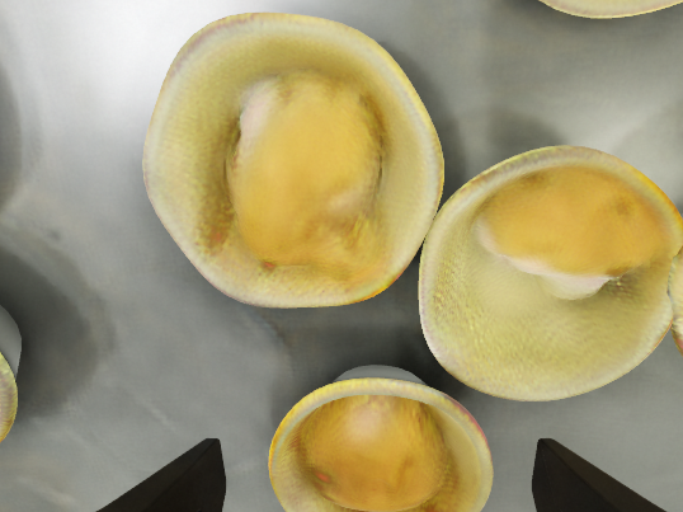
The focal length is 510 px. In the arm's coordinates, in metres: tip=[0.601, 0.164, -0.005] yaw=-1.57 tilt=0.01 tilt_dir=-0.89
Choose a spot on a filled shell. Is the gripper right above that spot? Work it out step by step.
Filled shell: at (540, 240)
Spot straight below the gripper: (377, 437)
Gap right in the image ~ 0.031 m
Gap up in the image ~ 0.048 m
Image right, in the arm's axes = (cos(yaw), sin(yaw)) = (cos(-1.57), sin(-1.57)) = (0.001, -1.000)
Image up, in the arm's axes = (-sin(yaw), cos(yaw)) = (1.000, 0.001)
Move = gap right * image right + gap up * image up = 0.031 * (0.001, -1.000) + 0.048 * (1.000, 0.001) = (0.048, -0.031) m
Goal = tip + move = (0.601, 0.164) + (0.048, -0.031) = (0.649, 0.133) m
Distance to move = sqrt(0.048**2 + (-0.031)**2) = 0.057 m
Lined up (within 0.02 m)? 0.057 >= 0.02, so no
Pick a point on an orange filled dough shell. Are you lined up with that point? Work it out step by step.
Orange filled dough shell: at (329, 458)
Spot straight below the gripper: (377, 437)
Gap right in the image ~ -0.011 m
Gap up in the image ~ -0.005 m
Image right, in the arm's axes = (cos(yaw), sin(yaw)) = (cos(-1.57), sin(-1.57)) = (0.001, -1.000)
Image up, in the arm's axes = (-sin(yaw), cos(yaw)) = (1.000, 0.001)
Move = gap right * image right + gap up * image up = -0.011 * (0.001, -1.000) + (-0.005) * (1.000, 0.001) = (-0.005, 0.011) m
Goal = tip + move = (0.601, 0.164) + (-0.005, 0.011) = (0.596, 0.175) m
Distance to move = sqrt((-0.005)**2 + 0.011**2) = 0.012 m
Lined up (within 0.02 m)? 0.012 < 0.02, so yes
